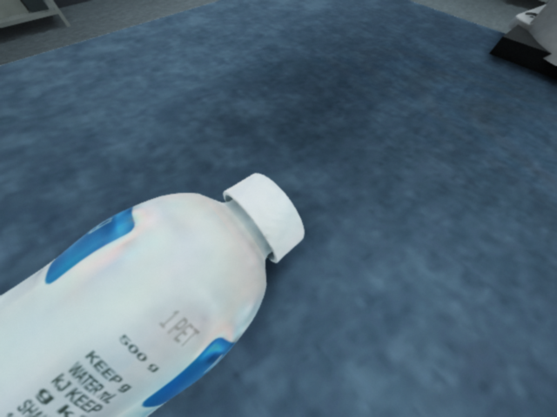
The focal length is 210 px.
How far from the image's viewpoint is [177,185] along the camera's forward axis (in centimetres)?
14.8

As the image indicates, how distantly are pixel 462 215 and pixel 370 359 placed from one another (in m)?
0.11

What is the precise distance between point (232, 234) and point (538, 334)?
0.535 ft

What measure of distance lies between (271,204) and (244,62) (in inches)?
8.66

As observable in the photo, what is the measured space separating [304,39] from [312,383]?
1.079 feet

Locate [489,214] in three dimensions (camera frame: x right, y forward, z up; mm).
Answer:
(142, 139, -4)

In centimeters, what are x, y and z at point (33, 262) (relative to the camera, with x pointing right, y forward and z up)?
(-14.4, 12.1, -3.2)

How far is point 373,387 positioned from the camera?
9.5 centimetres

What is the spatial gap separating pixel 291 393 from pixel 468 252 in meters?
0.13

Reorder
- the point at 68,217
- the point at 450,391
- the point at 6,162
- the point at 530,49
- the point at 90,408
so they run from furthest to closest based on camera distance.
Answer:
1. the point at 530,49
2. the point at 6,162
3. the point at 68,217
4. the point at 450,391
5. the point at 90,408

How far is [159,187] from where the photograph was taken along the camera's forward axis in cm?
14.7

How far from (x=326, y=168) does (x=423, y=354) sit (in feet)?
0.40

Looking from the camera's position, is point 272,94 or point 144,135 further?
point 272,94

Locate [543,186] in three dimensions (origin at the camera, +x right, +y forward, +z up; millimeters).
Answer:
(193, 150, 16)

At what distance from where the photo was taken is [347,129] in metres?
0.18

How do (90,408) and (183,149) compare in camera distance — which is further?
(183,149)

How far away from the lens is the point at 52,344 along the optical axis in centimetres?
4.7

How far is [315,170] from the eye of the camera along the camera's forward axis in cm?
15.5

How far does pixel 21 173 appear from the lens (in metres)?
0.15

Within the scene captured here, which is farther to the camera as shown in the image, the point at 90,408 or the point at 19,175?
the point at 19,175

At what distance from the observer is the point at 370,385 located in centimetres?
9.5

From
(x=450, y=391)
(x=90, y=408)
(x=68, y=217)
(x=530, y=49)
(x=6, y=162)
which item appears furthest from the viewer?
(x=530, y=49)

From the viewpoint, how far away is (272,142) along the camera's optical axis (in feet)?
0.55
